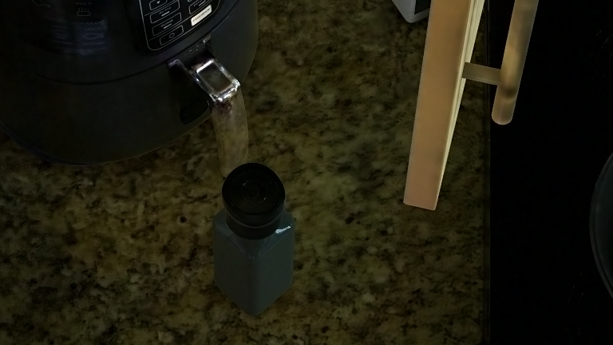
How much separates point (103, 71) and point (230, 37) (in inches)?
5.32

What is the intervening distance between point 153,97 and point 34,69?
4.30 inches

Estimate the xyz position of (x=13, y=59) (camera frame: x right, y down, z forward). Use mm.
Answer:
(-254, -98, 1632)

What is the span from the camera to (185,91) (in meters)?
1.714

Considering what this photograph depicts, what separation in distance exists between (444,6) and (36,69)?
30.05 inches

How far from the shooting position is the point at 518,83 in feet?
3.396

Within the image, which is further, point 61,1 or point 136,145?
point 136,145

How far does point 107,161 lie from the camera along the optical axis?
1.737 m

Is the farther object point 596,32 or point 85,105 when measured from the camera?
point 596,32

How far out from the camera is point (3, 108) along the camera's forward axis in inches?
67.93

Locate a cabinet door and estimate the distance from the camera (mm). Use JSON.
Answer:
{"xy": [448, 68], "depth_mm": 968}

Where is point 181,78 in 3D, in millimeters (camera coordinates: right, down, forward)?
(-112, -84, 1693)

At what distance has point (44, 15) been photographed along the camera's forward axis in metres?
1.567

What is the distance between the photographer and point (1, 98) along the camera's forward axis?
171.2 cm

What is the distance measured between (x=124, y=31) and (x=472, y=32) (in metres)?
0.570

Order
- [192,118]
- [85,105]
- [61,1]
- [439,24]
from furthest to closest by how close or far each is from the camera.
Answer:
[192,118]
[85,105]
[61,1]
[439,24]

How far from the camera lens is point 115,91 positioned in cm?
163.8

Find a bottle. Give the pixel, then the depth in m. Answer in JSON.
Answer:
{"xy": [255, 238], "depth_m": 1.594}

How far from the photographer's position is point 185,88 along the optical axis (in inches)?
67.32
